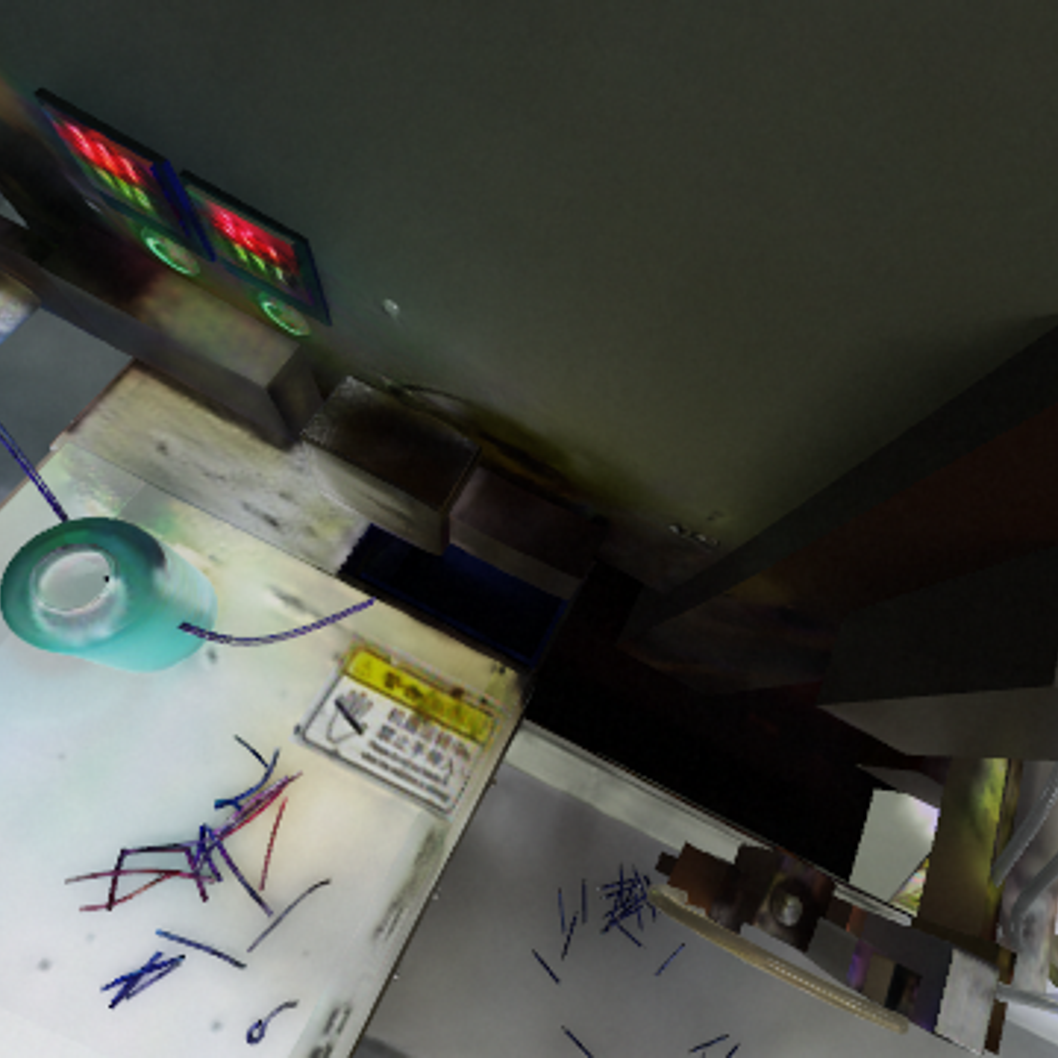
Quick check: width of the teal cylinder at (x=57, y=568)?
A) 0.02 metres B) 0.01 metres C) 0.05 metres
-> C) 0.05 metres
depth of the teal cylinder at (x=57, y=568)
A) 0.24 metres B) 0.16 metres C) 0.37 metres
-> A) 0.24 metres
